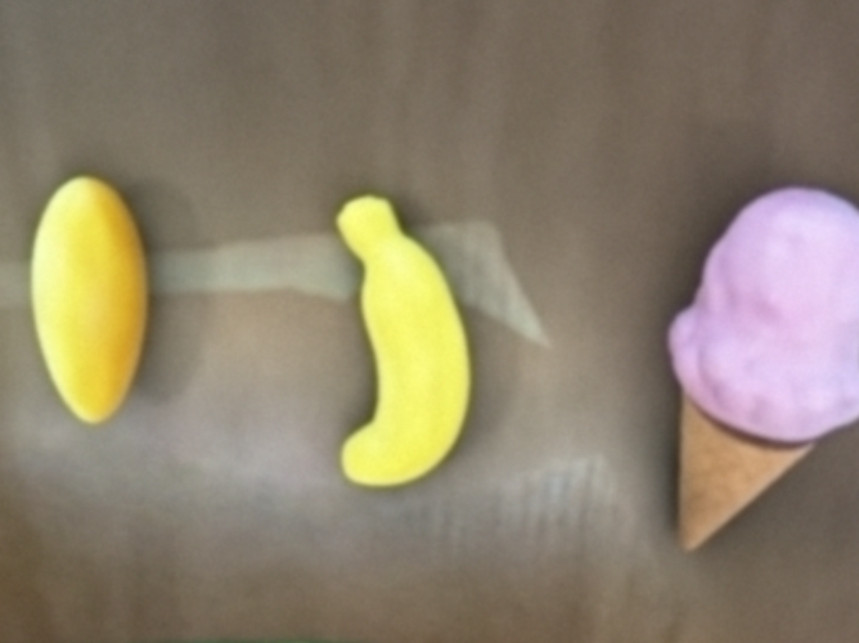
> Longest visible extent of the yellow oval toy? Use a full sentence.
In the real world, the longest dimension of the yellow oval toy is about 5.7 cm.
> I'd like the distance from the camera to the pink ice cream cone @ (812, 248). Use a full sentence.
The camera is separated from the pink ice cream cone @ (812, 248) by 14.1 cm.
